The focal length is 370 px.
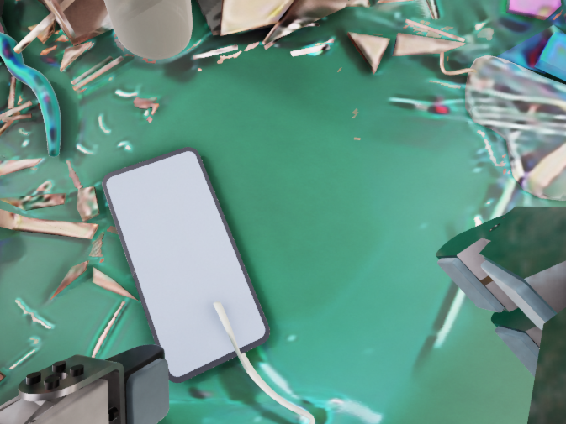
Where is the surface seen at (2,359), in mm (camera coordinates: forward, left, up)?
(244, 182, -96)

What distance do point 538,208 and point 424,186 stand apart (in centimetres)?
21.7

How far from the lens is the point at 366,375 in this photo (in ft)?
0.894

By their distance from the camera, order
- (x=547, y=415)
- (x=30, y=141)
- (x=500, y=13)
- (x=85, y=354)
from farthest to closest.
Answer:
(x=500, y=13) > (x=30, y=141) > (x=85, y=354) > (x=547, y=415)

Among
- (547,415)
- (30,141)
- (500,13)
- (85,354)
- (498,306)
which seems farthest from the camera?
(500,13)

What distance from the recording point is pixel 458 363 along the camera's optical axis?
0.283 m

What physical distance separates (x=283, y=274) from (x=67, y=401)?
7.23 inches

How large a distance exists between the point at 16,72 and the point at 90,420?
0.273 metres

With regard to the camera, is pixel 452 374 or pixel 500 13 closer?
pixel 452 374

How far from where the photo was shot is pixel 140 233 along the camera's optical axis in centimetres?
26.5

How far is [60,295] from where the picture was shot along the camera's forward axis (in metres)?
0.257

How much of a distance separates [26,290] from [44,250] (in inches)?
1.11

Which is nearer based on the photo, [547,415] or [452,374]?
[547,415]

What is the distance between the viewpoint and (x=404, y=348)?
28.1cm

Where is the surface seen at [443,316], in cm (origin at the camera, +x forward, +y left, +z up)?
(29.0, -12.3, -8.0)

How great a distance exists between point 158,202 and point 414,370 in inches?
8.80

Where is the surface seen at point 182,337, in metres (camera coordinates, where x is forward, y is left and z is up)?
(0.254, 0.068, -0.084)

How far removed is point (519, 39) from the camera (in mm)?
366

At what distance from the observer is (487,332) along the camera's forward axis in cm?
29.2

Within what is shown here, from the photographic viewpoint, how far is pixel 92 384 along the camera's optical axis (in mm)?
117

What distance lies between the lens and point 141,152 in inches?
11.33

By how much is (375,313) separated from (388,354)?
30 mm

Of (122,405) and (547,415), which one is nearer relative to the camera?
(547,415)
